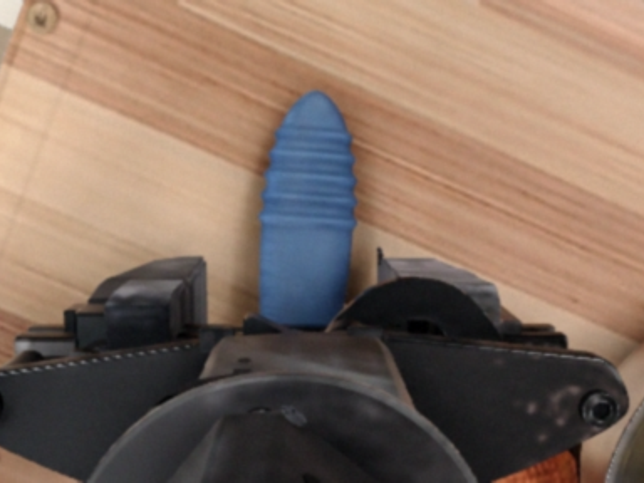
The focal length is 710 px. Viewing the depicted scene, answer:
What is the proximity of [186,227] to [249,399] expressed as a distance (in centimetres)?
12.5

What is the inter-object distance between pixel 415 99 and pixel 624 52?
0.052m

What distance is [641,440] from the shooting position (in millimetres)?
189

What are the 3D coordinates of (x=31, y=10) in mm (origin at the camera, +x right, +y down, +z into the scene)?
(-72, -57, 172)

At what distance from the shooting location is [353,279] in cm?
18.4

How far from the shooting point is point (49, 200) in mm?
179

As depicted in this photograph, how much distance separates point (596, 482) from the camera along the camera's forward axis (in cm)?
17.5

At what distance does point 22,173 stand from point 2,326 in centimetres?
4.1

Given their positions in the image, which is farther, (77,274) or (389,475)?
(77,274)

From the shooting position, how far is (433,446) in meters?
0.062

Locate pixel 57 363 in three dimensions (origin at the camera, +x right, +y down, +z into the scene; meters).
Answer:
(-0.039, 0.018, 0.104)

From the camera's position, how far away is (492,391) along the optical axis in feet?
0.349

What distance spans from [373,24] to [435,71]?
0.019m

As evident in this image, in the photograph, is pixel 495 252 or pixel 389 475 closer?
pixel 389 475

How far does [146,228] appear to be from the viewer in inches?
7.12

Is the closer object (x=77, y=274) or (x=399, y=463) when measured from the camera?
(x=399, y=463)

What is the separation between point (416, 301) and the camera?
113mm

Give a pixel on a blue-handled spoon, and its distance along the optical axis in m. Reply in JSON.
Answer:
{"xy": [290, 195], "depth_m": 0.166}
